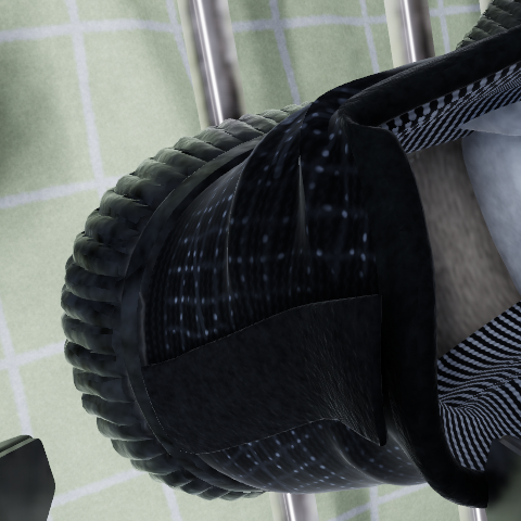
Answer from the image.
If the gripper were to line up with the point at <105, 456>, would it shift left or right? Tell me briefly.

The point at <105, 456> lies to the gripper's left.

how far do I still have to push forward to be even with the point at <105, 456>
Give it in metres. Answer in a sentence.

In the gripper's forward direction, the gap from the tips to the point at <105, 456> measures 0.087 m.

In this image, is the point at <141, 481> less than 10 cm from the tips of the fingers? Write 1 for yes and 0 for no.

0

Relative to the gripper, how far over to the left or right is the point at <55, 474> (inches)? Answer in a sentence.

The sideways correction needed to align the end effector with the point at <55, 474> is 2.8 in left.

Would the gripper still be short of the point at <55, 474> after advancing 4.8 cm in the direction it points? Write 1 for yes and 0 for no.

1

